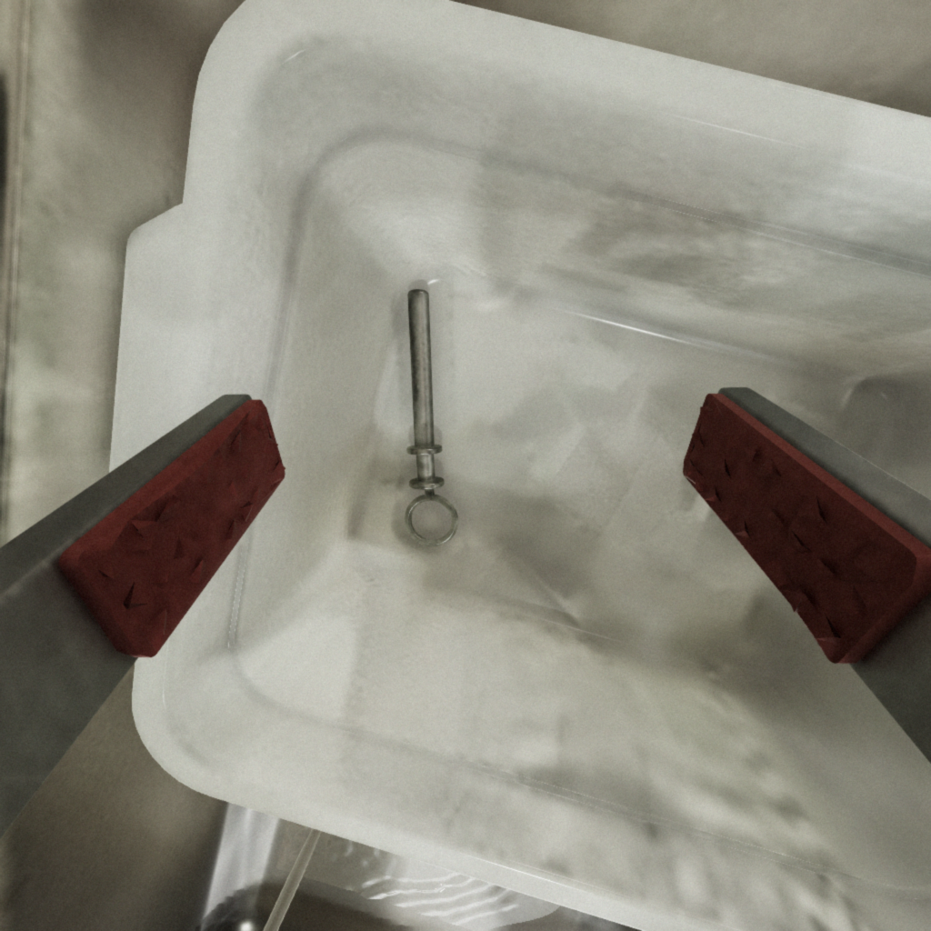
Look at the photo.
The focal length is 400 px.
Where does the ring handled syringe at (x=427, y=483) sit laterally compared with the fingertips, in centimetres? Left 2.4 centimetres.
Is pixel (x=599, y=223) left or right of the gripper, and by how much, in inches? Right 1.4 inches.
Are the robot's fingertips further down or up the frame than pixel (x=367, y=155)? Down.
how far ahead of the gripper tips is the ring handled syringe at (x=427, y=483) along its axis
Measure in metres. 0.099 metres.
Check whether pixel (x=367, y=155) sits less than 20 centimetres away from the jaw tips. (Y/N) Y.
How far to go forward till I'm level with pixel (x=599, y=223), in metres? 0.071 metres.
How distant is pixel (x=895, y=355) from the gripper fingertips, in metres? 0.182 metres.
